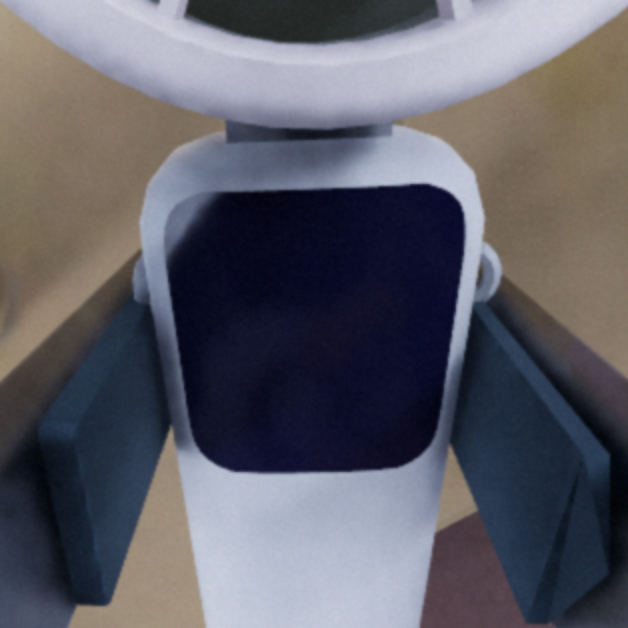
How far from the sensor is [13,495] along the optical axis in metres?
0.04

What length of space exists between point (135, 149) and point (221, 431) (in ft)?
0.46

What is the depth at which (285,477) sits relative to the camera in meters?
0.06

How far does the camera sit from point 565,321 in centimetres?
20.3

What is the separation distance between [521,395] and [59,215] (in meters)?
0.17

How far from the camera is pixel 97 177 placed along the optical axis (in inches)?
6.84

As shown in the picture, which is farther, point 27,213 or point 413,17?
point 27,213

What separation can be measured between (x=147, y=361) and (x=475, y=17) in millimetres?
47

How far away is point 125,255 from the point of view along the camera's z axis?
0.18 meters

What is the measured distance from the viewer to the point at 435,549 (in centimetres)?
38.3

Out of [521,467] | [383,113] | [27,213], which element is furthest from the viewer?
[27,213]

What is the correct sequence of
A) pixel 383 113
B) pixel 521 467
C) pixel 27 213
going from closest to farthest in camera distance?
pixel 383 113
pixel 521 467
pixel 27 213

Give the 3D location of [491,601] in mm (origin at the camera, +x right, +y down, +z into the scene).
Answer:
(106, 175, 326)

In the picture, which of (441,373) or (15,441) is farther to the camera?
(441,373)

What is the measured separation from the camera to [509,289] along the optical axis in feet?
0.22

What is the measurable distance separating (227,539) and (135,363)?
3.1 centimetres

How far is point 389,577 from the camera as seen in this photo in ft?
0.25

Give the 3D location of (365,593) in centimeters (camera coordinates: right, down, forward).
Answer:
(0.7, 4.1, 7.6)

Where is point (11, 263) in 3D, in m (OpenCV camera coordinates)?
(-0.113, -0.019, 0.183)

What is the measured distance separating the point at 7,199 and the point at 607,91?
0.20 m

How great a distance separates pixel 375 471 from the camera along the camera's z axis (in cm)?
6.4
